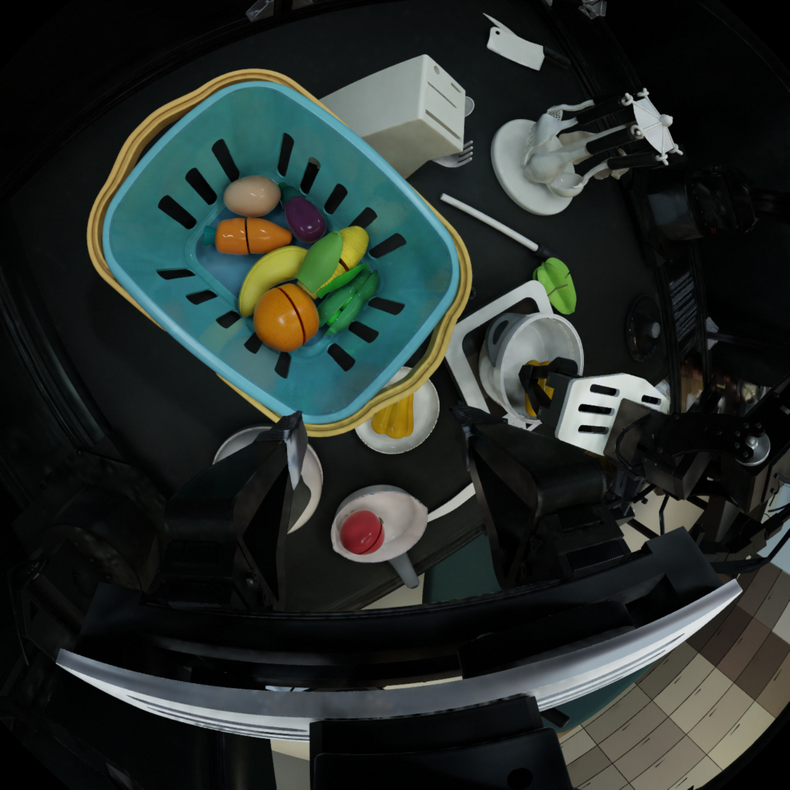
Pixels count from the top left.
I want to know the distance between the gripper fingertips and the toy corn cob at <318, 270>. approx. 17.5 cm
I need the approach-axis distance from the fingertips to the toy egg at <249, 193>. approx. 19.3 cm
Quick one: fingertip distance to the toy ladle? approx. 39.0 cm
The distance from the gripper fingertips to the toy carrot at <235, 229> is what? approx. 23.2 cm
What forward distance along the approach axis separates the fingertips from the toy eggplant? approx. 20.5 cm
Would the gripper have to move left or right to meet the point at <134, 567>? left
How far does the toy egg at <249, 193> sit to either side of the jaws? left 10.4 cm
